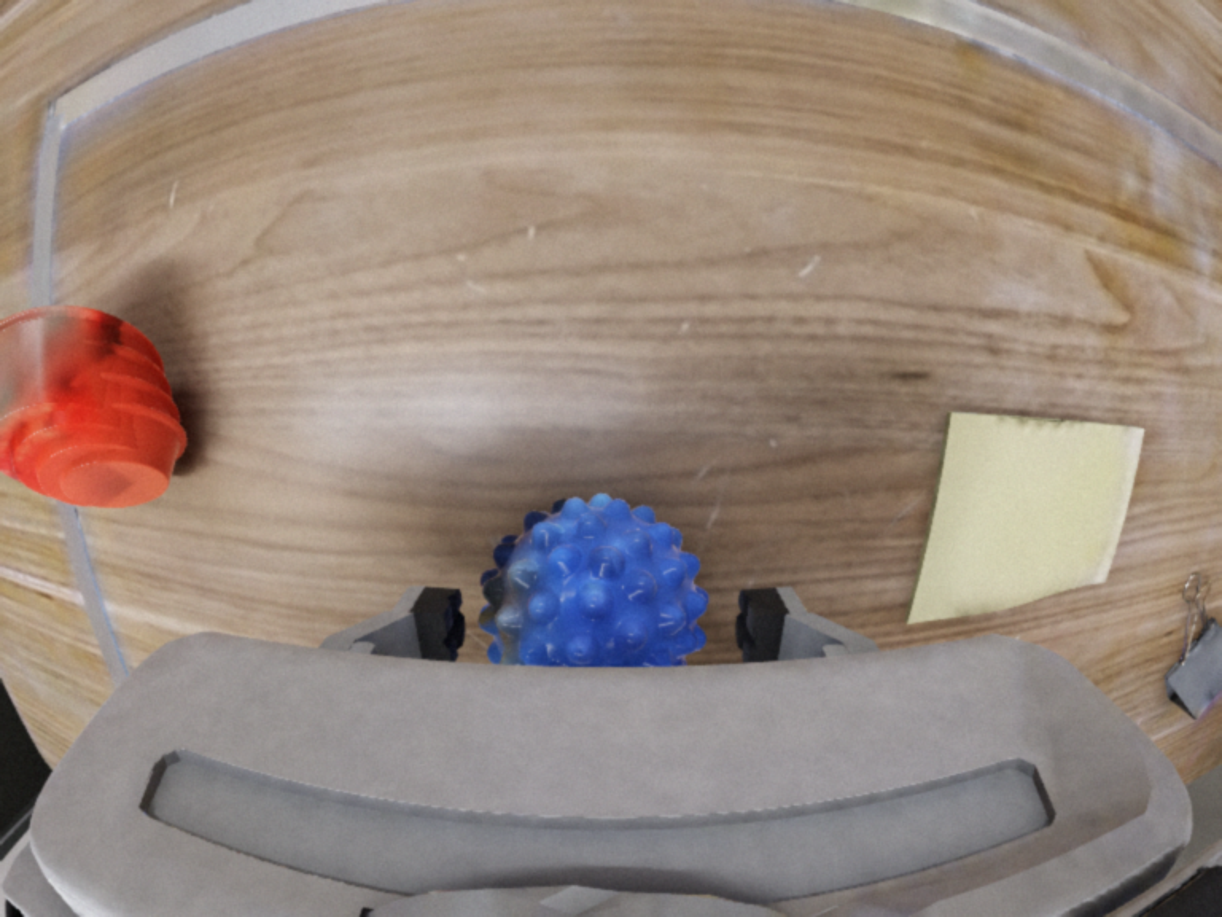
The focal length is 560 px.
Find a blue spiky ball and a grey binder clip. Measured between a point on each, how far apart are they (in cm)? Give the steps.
Blue spiky ball: at (594, 570), depth ≈ 12.4 cm
Grey binder clip: at (1190, 690), depth ≈ 18.5 cm
Gap across the image ≈ 37.9 cm
Depth gap = 18.5 - 12.4 = 6.1 cm
Total distance = √(gap across the image² + depth gap²) = √(37.9² + 6.1²) = 38.4 cm
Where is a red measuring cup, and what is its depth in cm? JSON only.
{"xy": [64, 427], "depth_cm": 10.8}
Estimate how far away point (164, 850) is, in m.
0.045
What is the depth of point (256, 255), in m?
0.152
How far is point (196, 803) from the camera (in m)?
0.057
